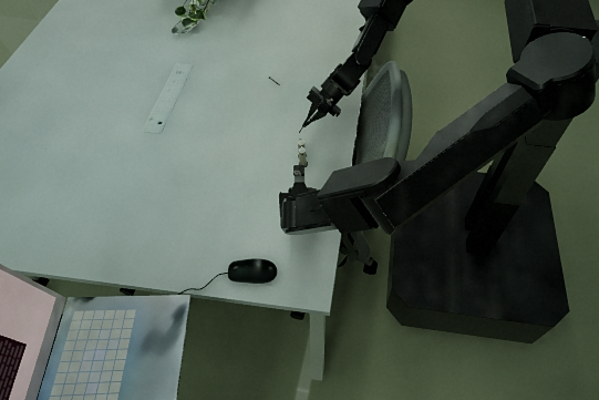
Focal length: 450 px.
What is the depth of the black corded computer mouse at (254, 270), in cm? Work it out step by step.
True size ≈ 11.7 cm
Opposite edges: (228, 270), (277, 270)
Size in pixels = 277 − 228 = 49 px
Distance from the camera = focal length × true size / size in pixels = 450 × 11.7 / 49 = 107.4 cm
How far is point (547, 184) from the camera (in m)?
2.154
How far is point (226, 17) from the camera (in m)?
1.704
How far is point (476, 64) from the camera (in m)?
2.657
